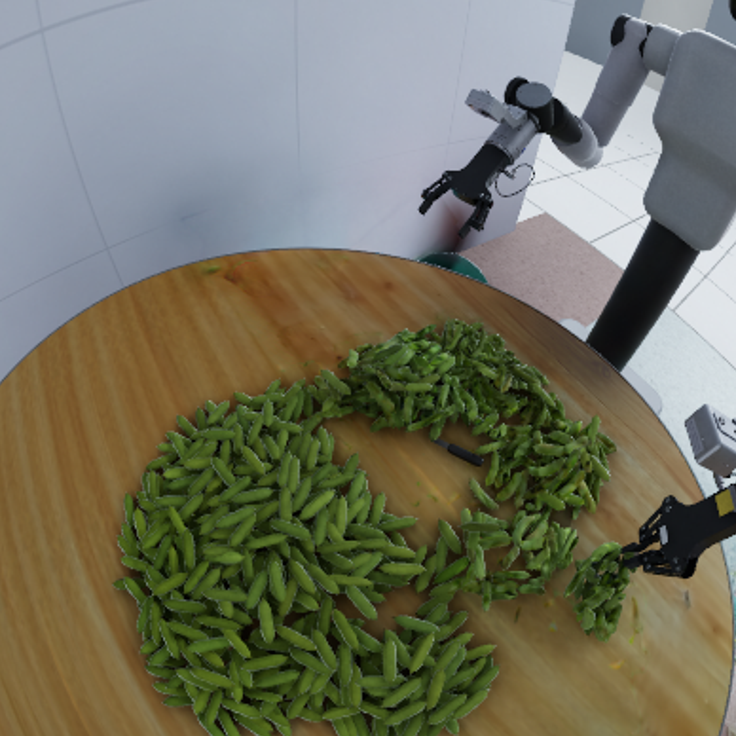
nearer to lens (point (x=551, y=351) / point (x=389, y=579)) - Point (x=389, y=579)
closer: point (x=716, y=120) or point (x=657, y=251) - Point (x=716, y=120)
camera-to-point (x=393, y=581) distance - 41.7 cm
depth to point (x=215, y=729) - 31.3 cm
